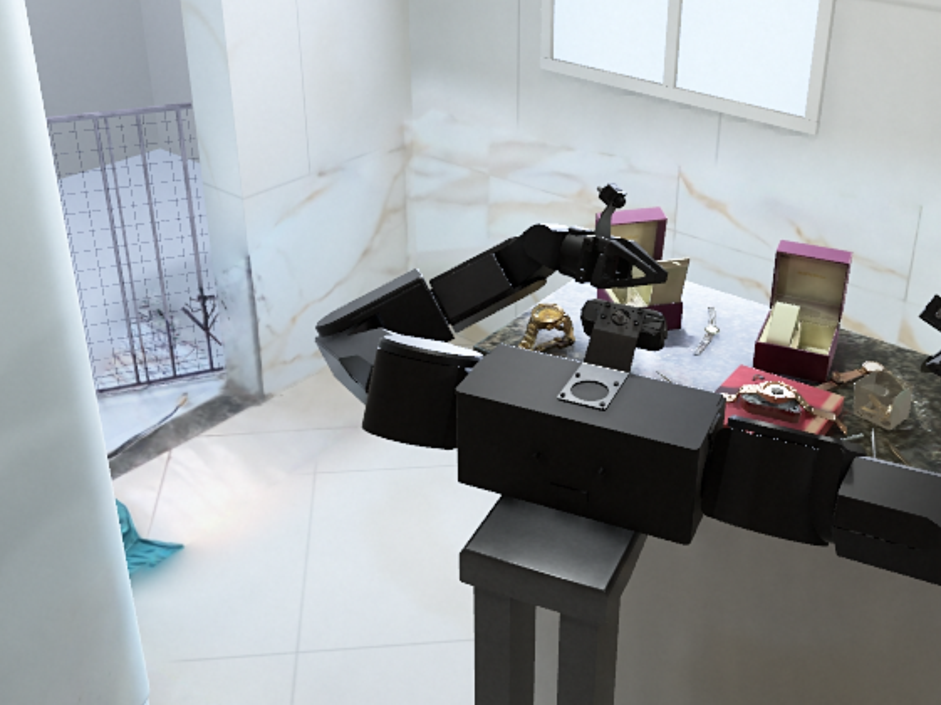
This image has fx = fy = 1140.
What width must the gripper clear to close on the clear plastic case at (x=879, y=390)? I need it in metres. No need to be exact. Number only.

0.1

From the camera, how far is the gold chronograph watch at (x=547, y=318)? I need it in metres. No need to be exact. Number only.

1.7

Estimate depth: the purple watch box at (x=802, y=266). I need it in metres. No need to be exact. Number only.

1.8

